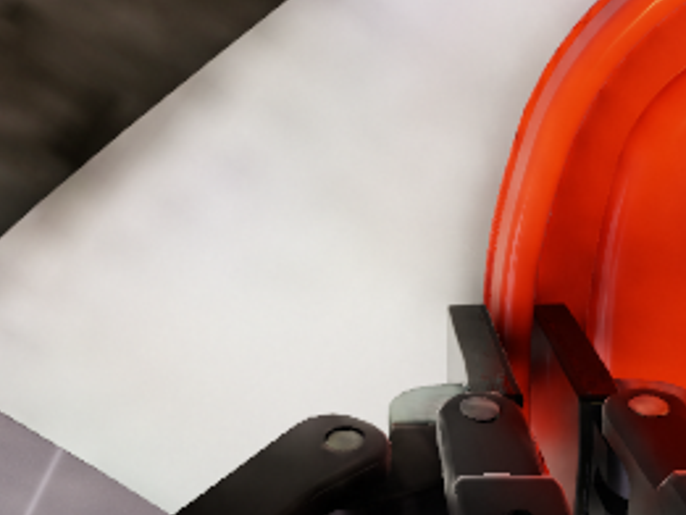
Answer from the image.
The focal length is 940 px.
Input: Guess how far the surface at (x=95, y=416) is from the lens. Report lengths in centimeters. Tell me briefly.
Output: From the viewpoint of this photo, the surface at (x=95, y=416) is 18.4 cm away.
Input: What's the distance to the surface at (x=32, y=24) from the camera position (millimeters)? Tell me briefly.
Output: The surface at (x=32, y=24) is at a depth of 162 mm.
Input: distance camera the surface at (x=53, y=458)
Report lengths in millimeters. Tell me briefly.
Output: Measured from the camera, the surface at (x=53, y=458) is 189 mm away.
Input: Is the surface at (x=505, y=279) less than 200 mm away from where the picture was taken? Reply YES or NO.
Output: YES
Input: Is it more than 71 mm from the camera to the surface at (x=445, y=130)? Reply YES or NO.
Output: YES
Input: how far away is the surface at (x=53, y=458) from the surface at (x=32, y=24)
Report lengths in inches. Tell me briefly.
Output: The distance separating the surface at (x=32, y=24) and the surface at (x=53, y=458) is roughly 3.3 in.
